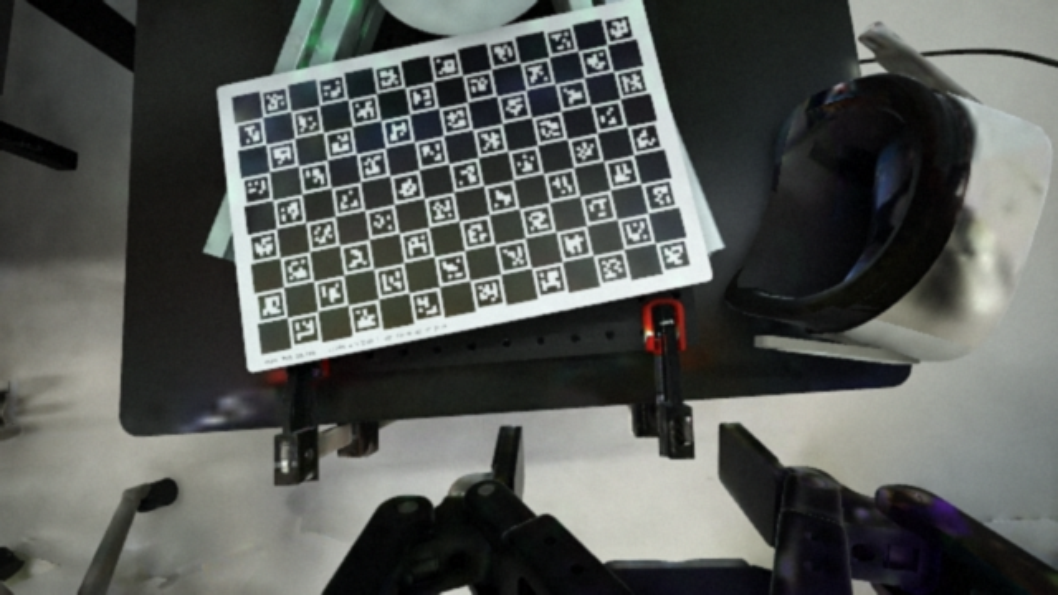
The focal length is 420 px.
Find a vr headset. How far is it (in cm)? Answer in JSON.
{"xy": [926, 232], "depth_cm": 22.8}
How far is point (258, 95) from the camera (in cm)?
29.3
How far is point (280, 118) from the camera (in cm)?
29.0
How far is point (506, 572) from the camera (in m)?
0.091
